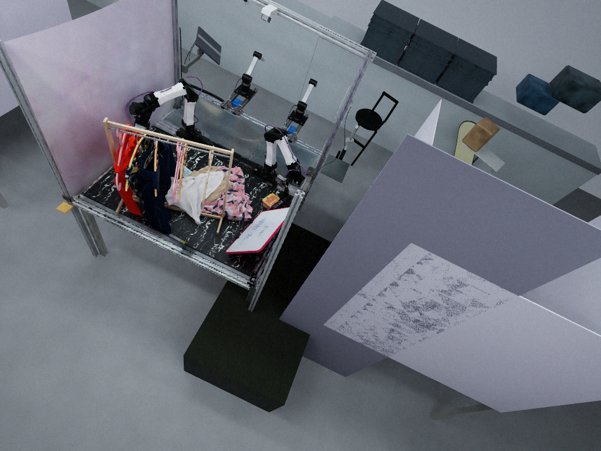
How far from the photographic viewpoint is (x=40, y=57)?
4.499ft

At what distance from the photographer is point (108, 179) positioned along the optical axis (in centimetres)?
209.0

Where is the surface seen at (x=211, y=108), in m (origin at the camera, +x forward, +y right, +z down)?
(2.686, -0.707, -0.930)

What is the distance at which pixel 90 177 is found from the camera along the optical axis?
6.704ft

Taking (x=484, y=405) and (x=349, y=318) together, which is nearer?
(x=349, y=318)

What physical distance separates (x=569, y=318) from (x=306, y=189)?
177.4 centimetres

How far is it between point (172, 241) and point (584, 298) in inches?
92.79

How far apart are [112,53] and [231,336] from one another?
1670 millimetres

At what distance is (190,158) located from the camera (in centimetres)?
235.4

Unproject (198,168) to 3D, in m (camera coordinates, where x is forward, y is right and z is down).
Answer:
(2.327, -0.705, -0.394)

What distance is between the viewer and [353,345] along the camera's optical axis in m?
2.096

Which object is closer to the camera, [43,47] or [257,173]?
[43,47]

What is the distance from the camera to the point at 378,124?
337.8 centimetres

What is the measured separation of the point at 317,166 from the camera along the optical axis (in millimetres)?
2516

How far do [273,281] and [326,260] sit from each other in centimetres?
91.9

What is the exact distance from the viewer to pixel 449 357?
177.0 cm
